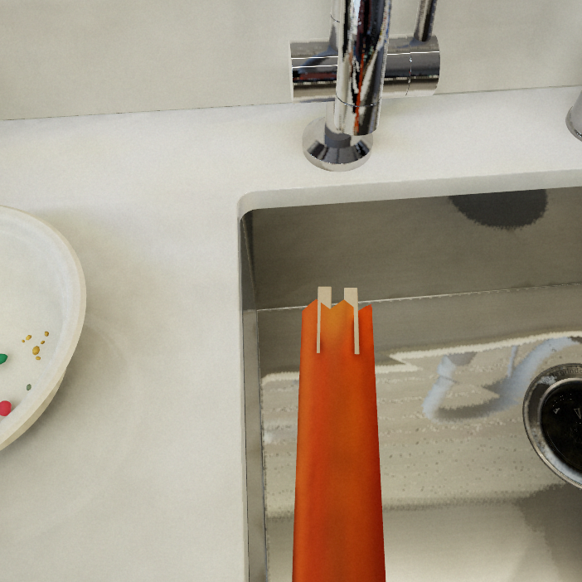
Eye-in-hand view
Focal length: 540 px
### Could you check which is nearer to the camera, the small faucet handle @ <424, 28> or the orange strip @ <340, 369>?
orange strip

### Could you check which is nearer to the camera, point <138, 351> or point <543, 129>?
point <138, 351>

### Could you check which is nearer to the camera, point <274, 274> or point <25, 560>?
point <25, 560>

### Could you check which is nearer to the camera, point <278, 453> or point <295, 88>?
point <295, 88>

### At what distance from the camera does point <492, 390> appear in cm? Number only.
47.3

### Give an estimate of the distance between the small faucet handle @ <424, 28> and the orange strip @ <340, 369>. Report lengths in cm. Number only.
23.7

